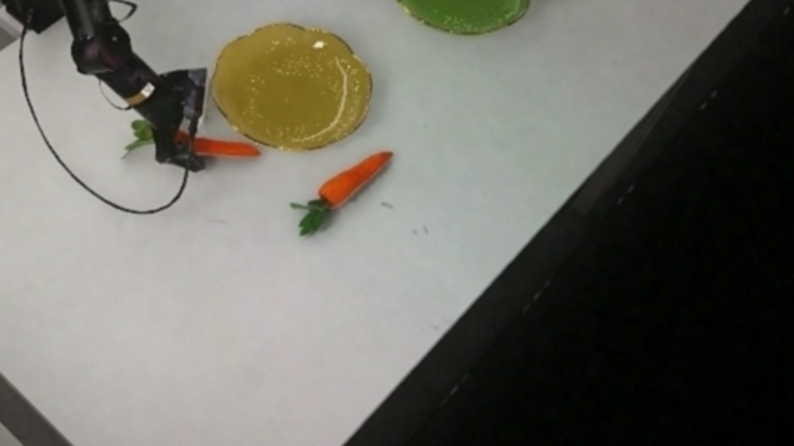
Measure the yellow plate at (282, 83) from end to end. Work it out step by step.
True size: about 24.2 cm
Edge pixels: (213, 73), (368, 102)
Size in pixels = sqrt((368 - 213)^2 + (102 - 73)^2) = 158 px
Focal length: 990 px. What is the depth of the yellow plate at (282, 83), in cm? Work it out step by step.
Distance = focal length * true size / size in pixels = 990 * 24.2 / 158 = 151.6 cm
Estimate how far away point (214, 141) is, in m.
1.460
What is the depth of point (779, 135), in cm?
252.9
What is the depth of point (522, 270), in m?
2.276
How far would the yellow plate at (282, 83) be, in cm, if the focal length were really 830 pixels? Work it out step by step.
Distance = focal length * true size / size in pixels = 830 * 24.2 / 158 = 127.1 cm
